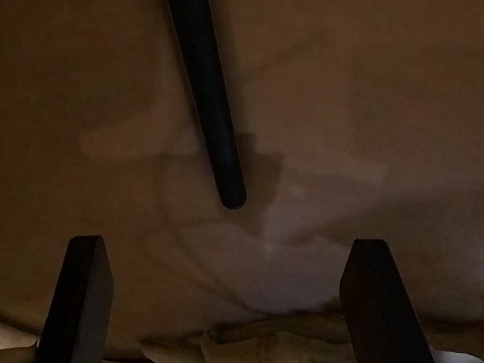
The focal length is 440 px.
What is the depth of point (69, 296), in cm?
8.7
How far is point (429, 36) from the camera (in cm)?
13.0
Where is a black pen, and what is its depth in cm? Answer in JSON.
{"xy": [205, 51], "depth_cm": 12.2}
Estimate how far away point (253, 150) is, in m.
0.167
